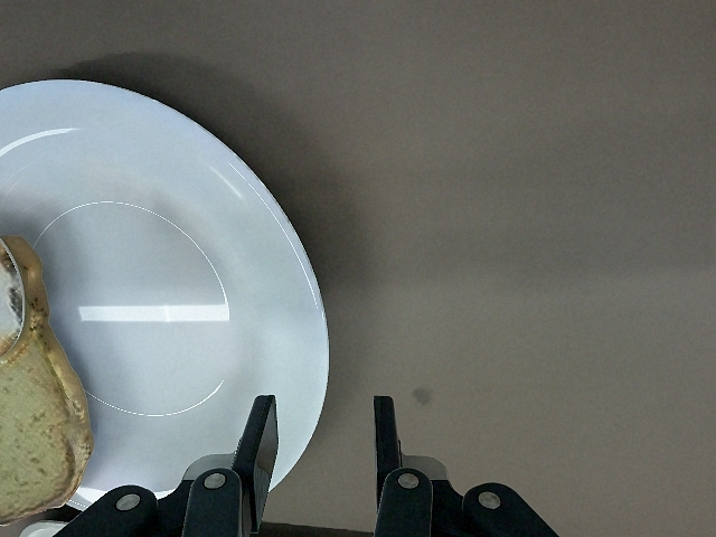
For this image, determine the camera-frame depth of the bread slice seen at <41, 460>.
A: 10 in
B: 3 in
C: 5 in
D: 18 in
A
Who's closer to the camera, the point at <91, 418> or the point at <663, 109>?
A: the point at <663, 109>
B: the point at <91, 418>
A
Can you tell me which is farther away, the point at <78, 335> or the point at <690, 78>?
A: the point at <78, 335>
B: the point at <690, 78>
A
